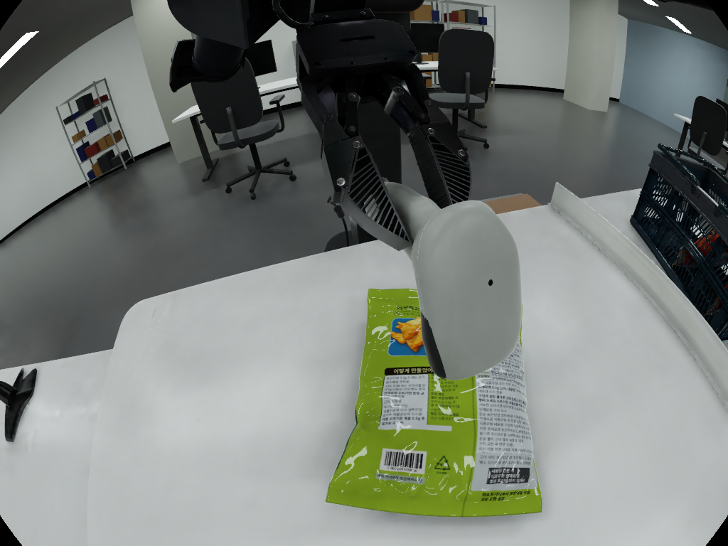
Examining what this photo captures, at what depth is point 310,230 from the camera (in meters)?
1.80

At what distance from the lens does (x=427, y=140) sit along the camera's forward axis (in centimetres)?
18.5

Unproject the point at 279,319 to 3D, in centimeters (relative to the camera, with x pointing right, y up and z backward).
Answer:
(-10.2, -5.6, -34.9)

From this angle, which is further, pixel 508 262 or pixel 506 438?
pixel 506 438

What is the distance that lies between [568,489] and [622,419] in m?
0.10

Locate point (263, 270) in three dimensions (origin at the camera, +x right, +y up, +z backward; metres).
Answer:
(-0.144, 0.004, -0.416)

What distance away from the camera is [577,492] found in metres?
0.17

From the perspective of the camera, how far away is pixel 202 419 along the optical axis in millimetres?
258

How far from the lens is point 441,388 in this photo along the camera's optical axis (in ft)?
0.73

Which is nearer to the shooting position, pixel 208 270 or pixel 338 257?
pixel 338 257

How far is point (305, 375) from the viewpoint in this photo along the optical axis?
0.29 meters

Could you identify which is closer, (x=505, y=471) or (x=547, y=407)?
(x=505, y=471)

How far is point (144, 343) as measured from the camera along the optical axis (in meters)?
0.33

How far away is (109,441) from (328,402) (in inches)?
11.08

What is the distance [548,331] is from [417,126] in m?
0.26

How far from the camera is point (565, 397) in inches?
9.27

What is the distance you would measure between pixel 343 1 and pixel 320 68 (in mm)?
72
